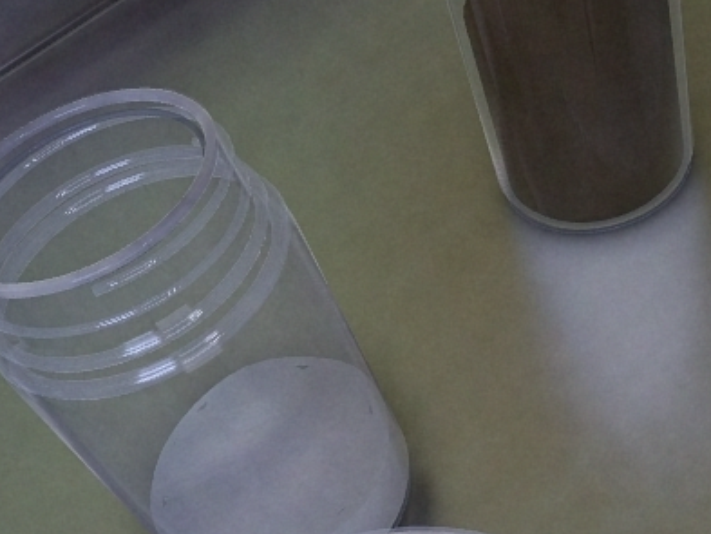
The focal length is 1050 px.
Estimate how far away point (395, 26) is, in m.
0.336
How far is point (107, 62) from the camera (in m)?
0.361
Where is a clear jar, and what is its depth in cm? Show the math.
Location: (237, 453)
Edge pixels: (39, 416), (318, 266)
Size in pixels = sqrt((318 - 39)^2 + (416 - 266)^2) = 317 px
Actual size ≈ 5.0 cm
Depth = focal length * actual size / size in pixels = 1050 * 5.0 / 317 = 16.6 cm
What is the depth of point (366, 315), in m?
0.260
